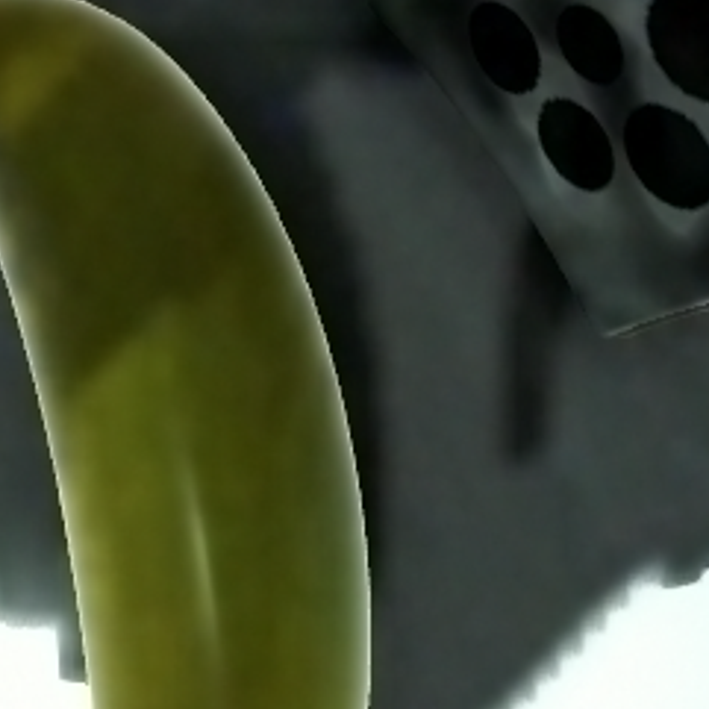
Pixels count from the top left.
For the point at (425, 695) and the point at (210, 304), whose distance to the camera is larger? The point at (425, 695), by depth.
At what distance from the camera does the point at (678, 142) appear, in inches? 2.8 inches or so.
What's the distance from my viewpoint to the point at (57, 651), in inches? Roughly 3.4 inches.
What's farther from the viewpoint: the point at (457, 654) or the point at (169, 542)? The point at (457, 654) is the farther one.
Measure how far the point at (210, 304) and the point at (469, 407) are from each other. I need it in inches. Around 2.3 inches, point to point.
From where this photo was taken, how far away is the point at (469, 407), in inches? Around 4.2 inches.
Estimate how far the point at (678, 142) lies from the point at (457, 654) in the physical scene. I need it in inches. I'd say 3.3 inches.
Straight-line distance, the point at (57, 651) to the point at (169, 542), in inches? About 2.0 inches apart.
